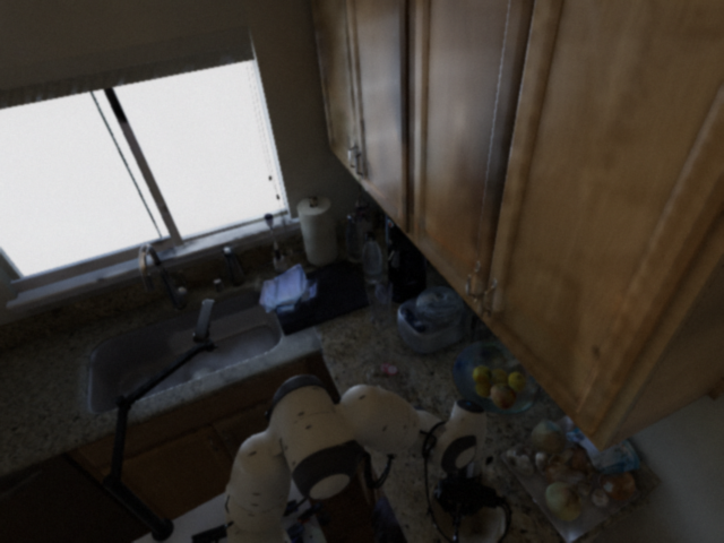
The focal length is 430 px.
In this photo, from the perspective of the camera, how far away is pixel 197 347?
4.451 ft

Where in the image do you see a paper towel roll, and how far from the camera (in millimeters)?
(310, 212), 1877 millimeters

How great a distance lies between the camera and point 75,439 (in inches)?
58.27

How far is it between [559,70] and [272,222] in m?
1.43

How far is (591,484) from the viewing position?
4.077 feet

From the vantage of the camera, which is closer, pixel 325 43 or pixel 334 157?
pixel 325 43

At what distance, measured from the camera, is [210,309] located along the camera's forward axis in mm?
1338

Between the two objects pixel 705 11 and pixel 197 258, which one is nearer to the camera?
pixel 705 11

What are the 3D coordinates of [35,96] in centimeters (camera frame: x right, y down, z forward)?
(-104.4, -55.9, 138.2)

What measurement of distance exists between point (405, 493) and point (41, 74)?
66.90 inches

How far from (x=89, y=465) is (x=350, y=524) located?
1.16 metres

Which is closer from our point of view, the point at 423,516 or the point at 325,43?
the point at 423,516

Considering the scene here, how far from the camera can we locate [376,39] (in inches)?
45.16

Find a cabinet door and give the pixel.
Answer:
[377, 143]

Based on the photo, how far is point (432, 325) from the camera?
1577mm

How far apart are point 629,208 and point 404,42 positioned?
2.192 ft

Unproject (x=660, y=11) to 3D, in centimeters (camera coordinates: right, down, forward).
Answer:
(33.5, -29.1, 48.5)

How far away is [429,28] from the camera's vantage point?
0.91 meters

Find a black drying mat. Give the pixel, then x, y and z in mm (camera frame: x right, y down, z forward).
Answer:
[345,286], at (-73, 68, 1922)

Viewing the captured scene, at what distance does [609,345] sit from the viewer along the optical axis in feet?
2.32
